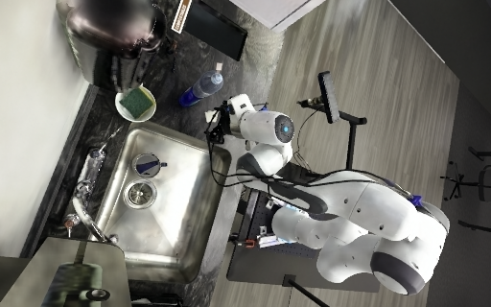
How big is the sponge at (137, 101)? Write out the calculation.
True size ≈ 8.4 cm
Edge pixels: (128, 110), (147, 93)
Apparent size = √((147 − 128)² + (110 − 93)²) = 25 px
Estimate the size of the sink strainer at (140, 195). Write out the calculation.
True size ≈ 8.3 cm
Edge pixels: (140, 183), (140, 204)
Apparent size = 204 − 183 = 21 px
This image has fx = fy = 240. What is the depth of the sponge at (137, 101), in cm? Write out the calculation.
Depth = focal length × true size ÷ apparent size = 240 × 8.4 ÷ 25 = 80.6 cm
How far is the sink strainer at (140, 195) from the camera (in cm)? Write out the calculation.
Depth = focal length × true size ÷ apparent size = 240 × 8.3 ÷ 21 = 94.9 cm
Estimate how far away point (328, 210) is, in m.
0.56
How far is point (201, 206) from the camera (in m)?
1.08
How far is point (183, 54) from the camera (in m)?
0.89
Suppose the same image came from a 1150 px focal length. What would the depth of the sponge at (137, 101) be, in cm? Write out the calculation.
Depth = focal length × true size ÷ apparent size = 1150 × 8.4 ÷ 25 = 386.4 cm
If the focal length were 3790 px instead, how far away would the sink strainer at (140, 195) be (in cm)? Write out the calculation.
Depth = focal length × true size ÷ apparent size = 3790 × 8.3 ÷ 21 = 1498.0 cm
